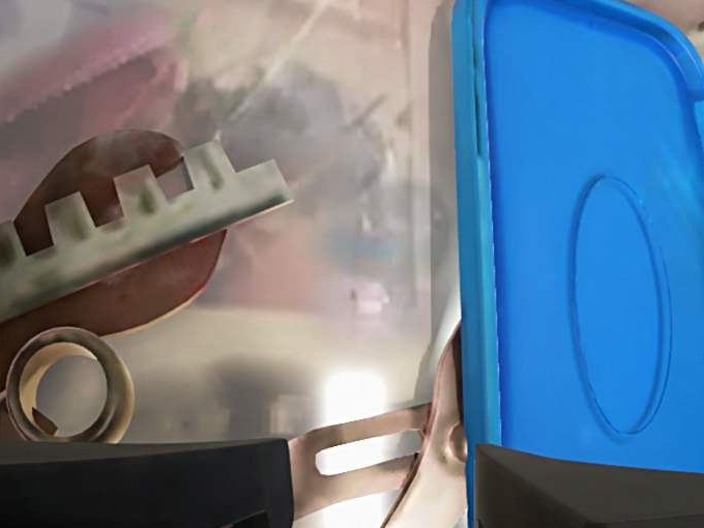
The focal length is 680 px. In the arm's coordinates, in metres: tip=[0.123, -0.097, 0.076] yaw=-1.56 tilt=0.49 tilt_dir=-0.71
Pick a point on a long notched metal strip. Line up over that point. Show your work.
Long notched metal strip: at (60, 265)
Going straight down, the gripper lands at: (324, 450)
Offset right in the picture ~ -0.067 m
Offset up in the picture ~ 0.039 m
Picture right, in the arm's axes = (cos(yaw), sin(yaw)) = (cos(-1.56), sin(-1.56)) = (0.011, -1.000)
Picture up, in the arm's axes = (-sin(yaw), cos(yaw)) = (1.000, 0.011)
Move = offset right * picture right + offset up * picture up = -0.067 * (0.011, -1.000) + 0.039 * (1.000, 0.011) = (0.038, 0.067) m
New position = tip + move = (0.123, -0.097) + (0.038, 0.067) = (0.161, -0.030) m
Distance to move = sqrt(0.038**2 + 0.067**2) = 0.077 m
Lined up before moving (within 0.02 m)? 0.077 >= 0.02, so no
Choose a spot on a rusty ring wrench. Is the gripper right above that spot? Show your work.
Rusty ring wrench: at (44, 351)
Going straight down, the gripper lands at: (324, 450)
Offset right in the picture ~ -0.066 m
Offset up in the picture ~ 0.018 m
Picture right, in the arm's axes = (cos(yaw), sin(yaw)) = (cos(-1.56), sin(-1.56)) = (0.011, -1.000)
Picture up, in the arm's axes = (-sin(yaw), cos(yaw)) = (1.000, 0.011)
Move = offset right * picture right + offset up * picture up = -0.066 * (0.011, -1.000) + 0.018 * (1.000, 0.011) = (0.017, 0.066) m
New position = tip + move = (0.123, -0.097) + (0.017, 0.066) = (0.140, -0.031) m
Distance to move = sqrt(0.017**2 + 0.066**2) = 0.068 m
Lined up (within 0.02 m)? 0.068 >= 0.02, so no
